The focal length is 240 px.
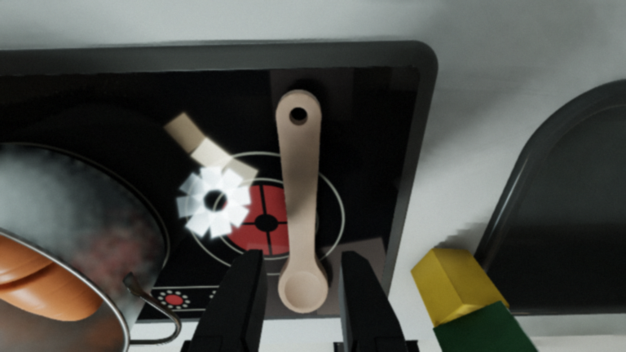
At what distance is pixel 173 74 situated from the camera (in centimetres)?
10.1

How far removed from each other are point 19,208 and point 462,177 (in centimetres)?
19.0

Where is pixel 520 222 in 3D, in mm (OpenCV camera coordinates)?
(192, 43, 226)

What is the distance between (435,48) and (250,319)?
126mm

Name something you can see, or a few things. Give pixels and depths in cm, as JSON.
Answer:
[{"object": "yellow block", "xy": [451, 284], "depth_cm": 13.7}, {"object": "wooden spoon", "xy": [300, 286], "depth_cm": 16.6}]

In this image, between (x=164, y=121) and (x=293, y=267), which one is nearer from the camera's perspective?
(x=164, y=121)

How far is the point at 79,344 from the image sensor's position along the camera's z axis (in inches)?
5.42

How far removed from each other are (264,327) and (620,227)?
0.34 meters

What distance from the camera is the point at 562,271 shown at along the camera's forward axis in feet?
0.69

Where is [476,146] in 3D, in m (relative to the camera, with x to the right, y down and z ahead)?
(0.083, -0.015, 0.124)

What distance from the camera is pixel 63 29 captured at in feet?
0.32

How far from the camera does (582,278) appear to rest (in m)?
0.21

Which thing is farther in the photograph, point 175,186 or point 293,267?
point 293,267

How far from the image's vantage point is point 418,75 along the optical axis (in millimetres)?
103

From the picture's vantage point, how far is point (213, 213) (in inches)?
5.43

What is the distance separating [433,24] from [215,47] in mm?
87

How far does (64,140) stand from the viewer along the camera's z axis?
0.12m
